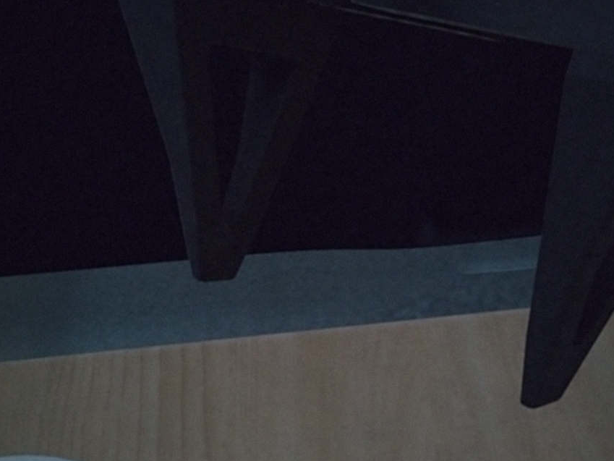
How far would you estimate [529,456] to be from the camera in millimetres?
488

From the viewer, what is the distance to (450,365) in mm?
544

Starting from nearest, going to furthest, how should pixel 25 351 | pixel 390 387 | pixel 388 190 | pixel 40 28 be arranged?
pixel 390 387 → pixel 40 28 → pixel 388 190 → pixel 25 351

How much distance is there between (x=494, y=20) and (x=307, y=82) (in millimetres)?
97

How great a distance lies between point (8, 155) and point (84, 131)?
3.82 inches

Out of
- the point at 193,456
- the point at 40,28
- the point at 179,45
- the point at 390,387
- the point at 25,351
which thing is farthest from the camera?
the point at 25,351

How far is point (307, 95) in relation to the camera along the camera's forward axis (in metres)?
0.305

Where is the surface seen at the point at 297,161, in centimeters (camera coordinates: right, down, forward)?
(-1.2, -8.6, 141.1)

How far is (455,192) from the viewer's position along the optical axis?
143.0cm

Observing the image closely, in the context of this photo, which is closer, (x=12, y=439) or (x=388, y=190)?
(x=12, y=439)

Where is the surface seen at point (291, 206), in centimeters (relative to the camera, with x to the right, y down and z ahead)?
(-1.9, -3.0, 144.3)

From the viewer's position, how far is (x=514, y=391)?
52.5cm

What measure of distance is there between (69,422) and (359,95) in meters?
0.887

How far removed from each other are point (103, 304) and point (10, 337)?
14.2 cm

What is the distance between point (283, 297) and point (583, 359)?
141.6cm

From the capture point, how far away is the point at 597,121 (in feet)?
0.670

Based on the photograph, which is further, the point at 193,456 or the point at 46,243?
the point at 46,243

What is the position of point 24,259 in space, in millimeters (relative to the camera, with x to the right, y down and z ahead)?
(-360, 37, 1447)

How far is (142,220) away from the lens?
4.702 feet

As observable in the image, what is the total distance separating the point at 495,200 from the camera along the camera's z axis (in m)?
1.432

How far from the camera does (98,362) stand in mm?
562

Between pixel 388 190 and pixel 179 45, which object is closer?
pixel 179 45

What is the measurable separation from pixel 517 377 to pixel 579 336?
0.297m
